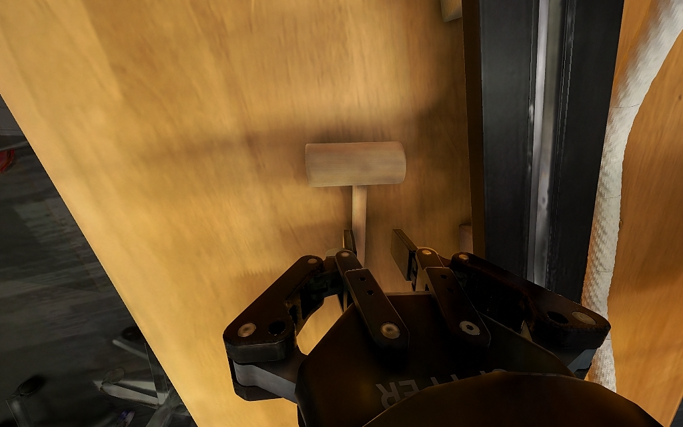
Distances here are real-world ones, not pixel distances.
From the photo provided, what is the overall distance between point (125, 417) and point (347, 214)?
1837 millimetres

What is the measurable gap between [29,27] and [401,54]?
226 millimetres

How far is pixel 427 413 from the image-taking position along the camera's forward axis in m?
0.03

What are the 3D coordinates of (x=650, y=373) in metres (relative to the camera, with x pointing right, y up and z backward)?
(0.382, -0.198, -0.269)

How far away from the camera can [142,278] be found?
0.18m

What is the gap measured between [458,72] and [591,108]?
7.7cm

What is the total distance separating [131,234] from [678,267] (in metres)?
0.51

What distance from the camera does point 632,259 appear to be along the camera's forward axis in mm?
214

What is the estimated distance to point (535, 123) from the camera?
4.74 inches

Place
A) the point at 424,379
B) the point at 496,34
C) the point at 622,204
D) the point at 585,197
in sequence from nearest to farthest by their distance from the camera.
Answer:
the point at 424,379, the point at 496,34, the point at 585,197, the point at 622,204

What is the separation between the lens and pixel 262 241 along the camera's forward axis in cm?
18.0

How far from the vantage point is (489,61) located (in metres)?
0.10

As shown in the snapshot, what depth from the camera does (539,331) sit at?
79mm

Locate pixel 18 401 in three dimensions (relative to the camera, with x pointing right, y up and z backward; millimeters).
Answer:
(-1489, -868, -1003)

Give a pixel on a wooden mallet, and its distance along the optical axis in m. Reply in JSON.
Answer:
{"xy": [372, 169], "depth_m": 0.136}

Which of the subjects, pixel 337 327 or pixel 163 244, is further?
pixel 163 244

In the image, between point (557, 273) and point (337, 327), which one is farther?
point (557, 273)

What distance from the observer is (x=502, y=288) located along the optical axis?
10.0cm
